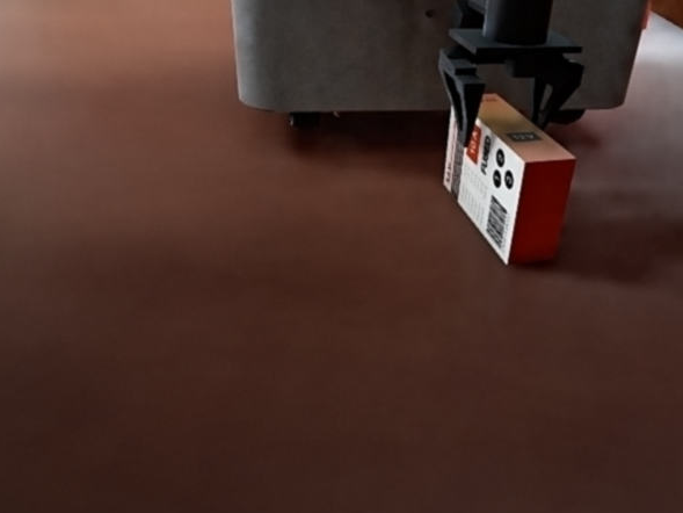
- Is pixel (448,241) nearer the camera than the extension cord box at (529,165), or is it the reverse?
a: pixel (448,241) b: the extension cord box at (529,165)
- b
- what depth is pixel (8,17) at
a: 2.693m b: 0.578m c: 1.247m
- c
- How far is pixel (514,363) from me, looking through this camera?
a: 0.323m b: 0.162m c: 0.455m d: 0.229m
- c
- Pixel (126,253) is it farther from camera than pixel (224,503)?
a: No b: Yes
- b
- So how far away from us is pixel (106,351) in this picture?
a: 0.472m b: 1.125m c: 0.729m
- a
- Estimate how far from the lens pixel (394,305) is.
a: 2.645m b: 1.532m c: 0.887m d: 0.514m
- d
